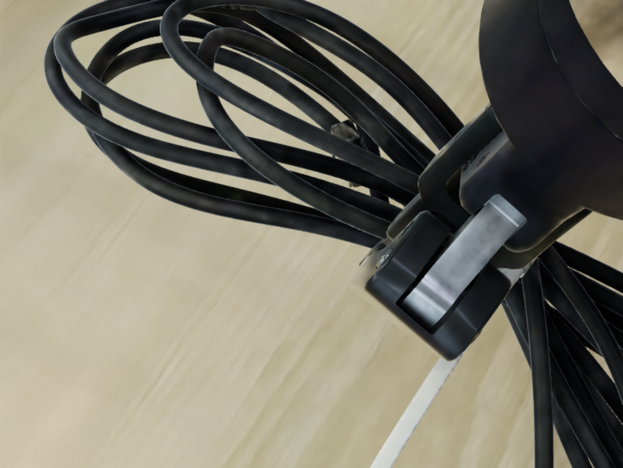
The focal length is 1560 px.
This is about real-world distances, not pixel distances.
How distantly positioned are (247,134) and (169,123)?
164 millimetres

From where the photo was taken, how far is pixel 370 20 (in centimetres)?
62.4

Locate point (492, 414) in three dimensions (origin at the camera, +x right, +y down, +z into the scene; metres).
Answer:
(0.062, 0.062, 0.536)

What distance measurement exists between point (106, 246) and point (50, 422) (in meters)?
0.07

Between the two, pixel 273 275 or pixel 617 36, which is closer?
pixel 617 36

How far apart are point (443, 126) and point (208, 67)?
7.2 cm

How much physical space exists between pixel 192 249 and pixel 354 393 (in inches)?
3.29

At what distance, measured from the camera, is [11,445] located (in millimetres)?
537

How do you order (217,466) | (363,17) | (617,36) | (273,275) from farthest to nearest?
(363,17)
(273,275)
(217,466)
(617,36)

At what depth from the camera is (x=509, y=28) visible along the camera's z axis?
0.32m

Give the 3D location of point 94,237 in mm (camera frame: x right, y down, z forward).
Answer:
(-80, 1, 578)

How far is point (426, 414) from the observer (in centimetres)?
53.7

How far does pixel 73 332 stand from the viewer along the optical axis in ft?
1.83

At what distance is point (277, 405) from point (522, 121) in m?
0.24

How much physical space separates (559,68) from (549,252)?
141mm

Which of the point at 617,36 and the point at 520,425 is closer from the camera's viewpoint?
the point at 617,36

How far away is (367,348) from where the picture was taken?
551 millimetres

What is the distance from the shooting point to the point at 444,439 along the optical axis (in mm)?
533

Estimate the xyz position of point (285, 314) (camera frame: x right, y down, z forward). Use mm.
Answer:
(-9, 29, 559)

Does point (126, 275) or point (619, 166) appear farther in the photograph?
point (126, 275)

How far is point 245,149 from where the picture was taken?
43.0 centimetres

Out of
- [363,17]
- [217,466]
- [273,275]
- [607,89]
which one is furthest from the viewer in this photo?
[363,17]

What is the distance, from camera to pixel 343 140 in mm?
429
